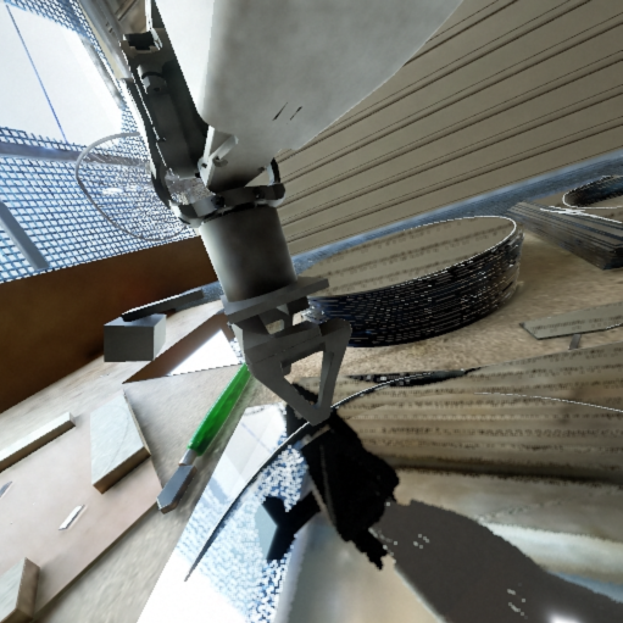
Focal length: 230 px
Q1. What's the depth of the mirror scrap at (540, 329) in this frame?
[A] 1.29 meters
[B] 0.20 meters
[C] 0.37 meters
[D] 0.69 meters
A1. B

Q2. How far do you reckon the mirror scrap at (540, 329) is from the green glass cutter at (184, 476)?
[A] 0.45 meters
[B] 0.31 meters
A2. B

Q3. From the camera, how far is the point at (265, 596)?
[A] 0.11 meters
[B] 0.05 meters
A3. A

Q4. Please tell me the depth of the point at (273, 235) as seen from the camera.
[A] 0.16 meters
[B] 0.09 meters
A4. A

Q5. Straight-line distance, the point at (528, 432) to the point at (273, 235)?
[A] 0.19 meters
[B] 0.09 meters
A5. A

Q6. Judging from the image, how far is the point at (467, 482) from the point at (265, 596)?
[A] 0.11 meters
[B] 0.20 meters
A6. A

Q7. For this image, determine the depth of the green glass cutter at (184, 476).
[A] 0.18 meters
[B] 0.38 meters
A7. A

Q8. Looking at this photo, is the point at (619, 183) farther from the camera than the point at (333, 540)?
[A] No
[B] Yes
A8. B

